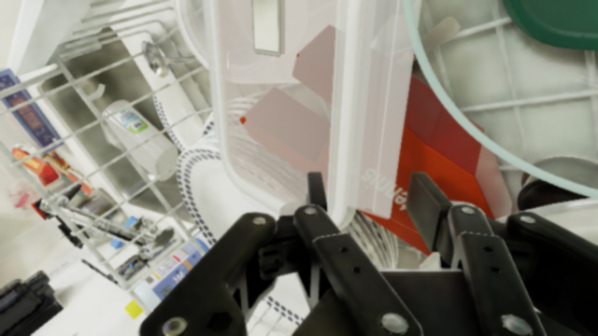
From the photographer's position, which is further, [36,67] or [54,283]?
[54,283]

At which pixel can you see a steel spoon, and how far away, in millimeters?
(154, 61), 418 millimeters

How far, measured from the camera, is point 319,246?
0.326 feet

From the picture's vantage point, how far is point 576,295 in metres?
0.103

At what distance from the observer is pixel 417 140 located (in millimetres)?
183

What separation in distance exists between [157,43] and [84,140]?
0.837 m

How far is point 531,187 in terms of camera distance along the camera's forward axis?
19.0 centimetres

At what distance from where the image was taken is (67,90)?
1.031m

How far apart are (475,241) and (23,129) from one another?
52.80 inches

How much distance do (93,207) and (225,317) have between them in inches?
49.59

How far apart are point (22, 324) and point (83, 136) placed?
533 mm

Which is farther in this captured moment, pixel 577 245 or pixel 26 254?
pixel 26 254

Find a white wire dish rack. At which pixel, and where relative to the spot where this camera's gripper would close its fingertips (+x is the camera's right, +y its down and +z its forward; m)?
(49,25), offset (-0.205, -0.108, 0.066)

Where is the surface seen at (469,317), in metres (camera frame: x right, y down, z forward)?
(0.041, 0.036, 0.082)

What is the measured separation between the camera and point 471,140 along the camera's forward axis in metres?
0.198

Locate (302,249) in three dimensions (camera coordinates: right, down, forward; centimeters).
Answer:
(0.1, 2.9, 12.1)

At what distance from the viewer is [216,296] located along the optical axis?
0.284ft

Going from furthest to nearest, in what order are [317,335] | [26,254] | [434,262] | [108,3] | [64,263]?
[26,254], [64,263], [108,3], [434,262], [317,335]

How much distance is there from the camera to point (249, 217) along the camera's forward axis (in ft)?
0.400
